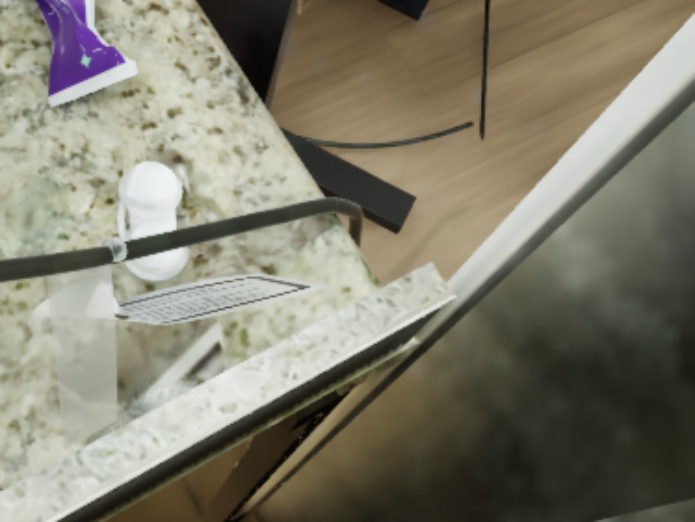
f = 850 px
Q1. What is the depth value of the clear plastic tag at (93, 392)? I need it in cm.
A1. approximately 35 cm

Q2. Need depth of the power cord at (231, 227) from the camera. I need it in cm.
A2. approximately 39 cm

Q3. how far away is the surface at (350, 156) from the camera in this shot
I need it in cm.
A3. approximately 146 cm

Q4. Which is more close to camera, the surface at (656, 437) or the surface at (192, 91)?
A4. the surface at (656, 437)

